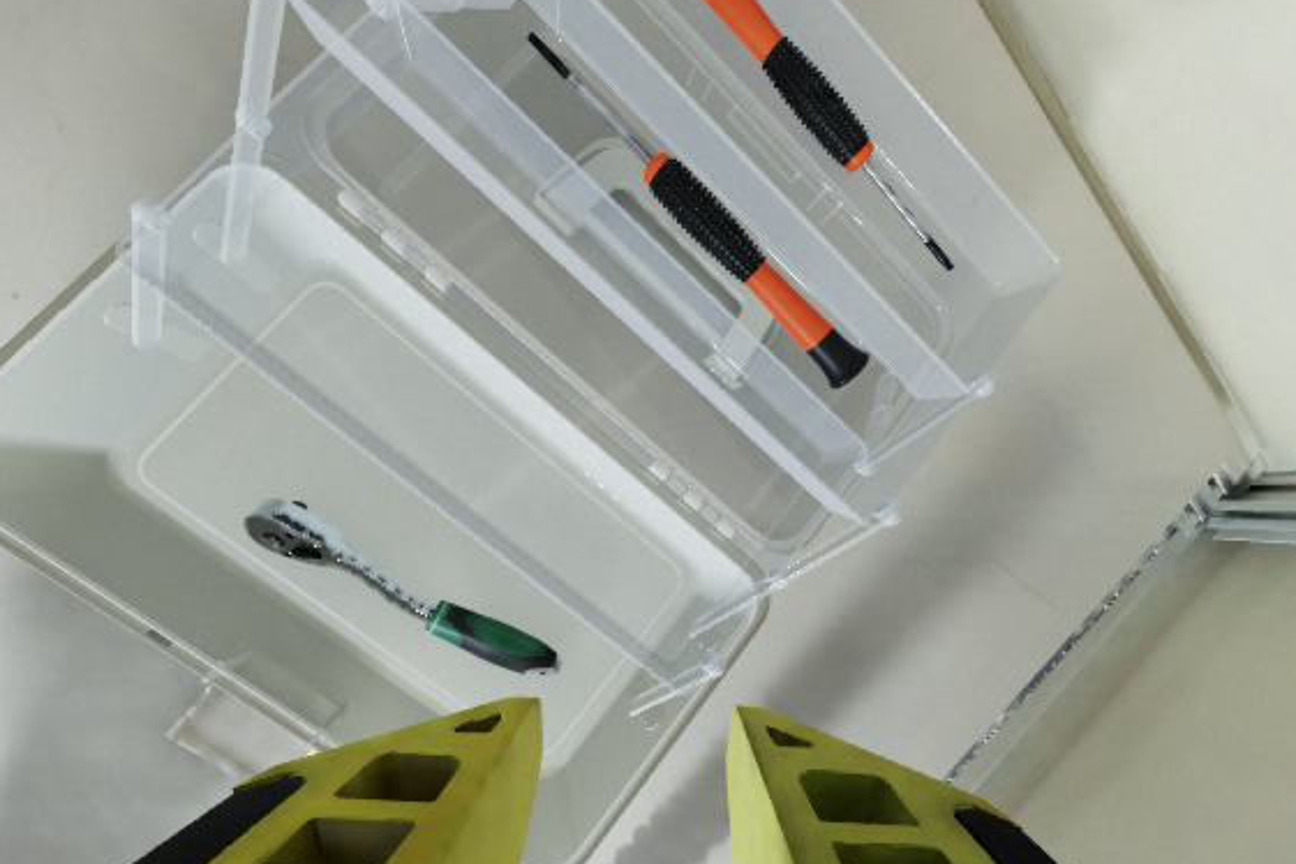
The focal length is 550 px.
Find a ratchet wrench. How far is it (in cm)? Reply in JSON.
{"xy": [310, 539], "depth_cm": 23.9}
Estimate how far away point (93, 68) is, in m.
0.240
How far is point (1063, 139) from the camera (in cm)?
36.8
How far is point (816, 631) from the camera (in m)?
0.324
